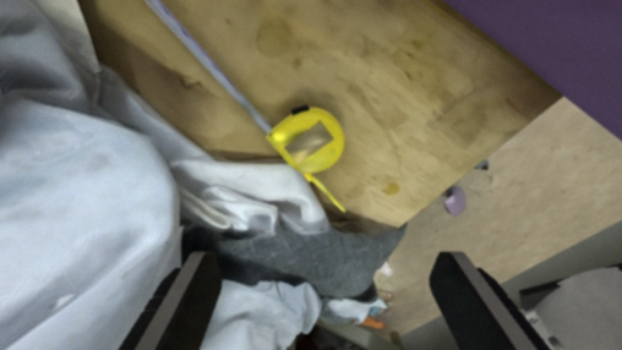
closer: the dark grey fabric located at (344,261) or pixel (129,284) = pixel (129,284)
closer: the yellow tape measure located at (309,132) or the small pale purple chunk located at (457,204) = yellow tape measure
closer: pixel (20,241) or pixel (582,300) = pixel (20,241)
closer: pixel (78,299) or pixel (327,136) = pixel (78,299)
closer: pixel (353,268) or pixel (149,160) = pixel (149,160)
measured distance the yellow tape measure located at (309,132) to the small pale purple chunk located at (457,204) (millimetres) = 1138
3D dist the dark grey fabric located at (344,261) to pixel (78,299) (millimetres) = 221
